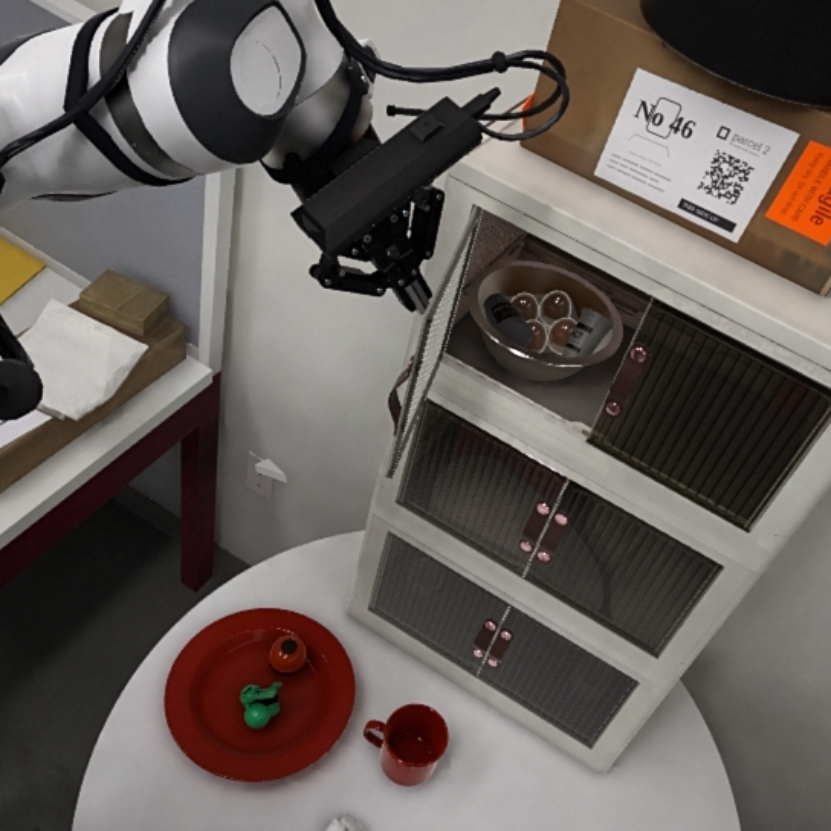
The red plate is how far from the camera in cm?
125
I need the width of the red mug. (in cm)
10
